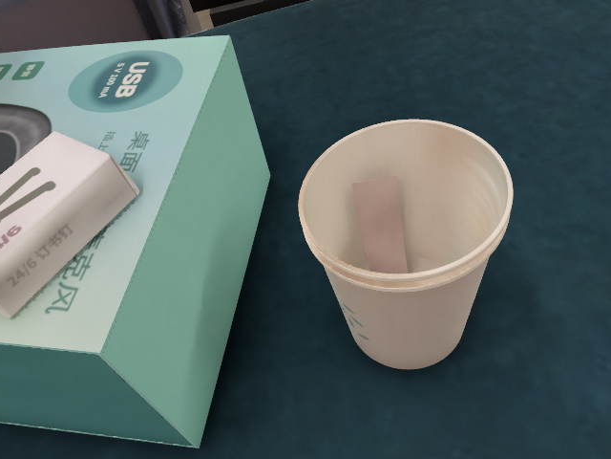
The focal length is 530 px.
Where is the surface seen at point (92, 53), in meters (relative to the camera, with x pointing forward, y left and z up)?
(0.259, 0.107, 0.088)

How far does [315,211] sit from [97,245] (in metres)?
0.080

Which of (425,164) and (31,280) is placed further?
(425,164)

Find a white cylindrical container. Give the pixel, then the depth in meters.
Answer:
(450, 257), 0.241 meters

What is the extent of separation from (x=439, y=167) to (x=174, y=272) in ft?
0.366

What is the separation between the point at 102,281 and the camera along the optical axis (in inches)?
6.64

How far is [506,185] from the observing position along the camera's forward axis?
176 millimetres

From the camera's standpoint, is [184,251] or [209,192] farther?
[209,192]

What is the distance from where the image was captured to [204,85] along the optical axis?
0.743 ft

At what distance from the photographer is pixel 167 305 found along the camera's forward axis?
0.637 ft

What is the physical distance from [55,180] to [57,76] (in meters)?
0.100

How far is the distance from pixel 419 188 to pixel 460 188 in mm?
19

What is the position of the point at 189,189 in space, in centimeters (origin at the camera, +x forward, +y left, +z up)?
(21.0, 4.7, 1.6)

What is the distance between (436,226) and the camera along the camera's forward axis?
0.770 ft

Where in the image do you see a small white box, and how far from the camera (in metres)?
(61, 178), 0.177 metres

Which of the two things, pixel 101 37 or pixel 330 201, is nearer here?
pixel 330 201

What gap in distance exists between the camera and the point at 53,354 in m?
0.161

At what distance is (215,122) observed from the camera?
23.4 centimetres

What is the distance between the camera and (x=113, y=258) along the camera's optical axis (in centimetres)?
17.4
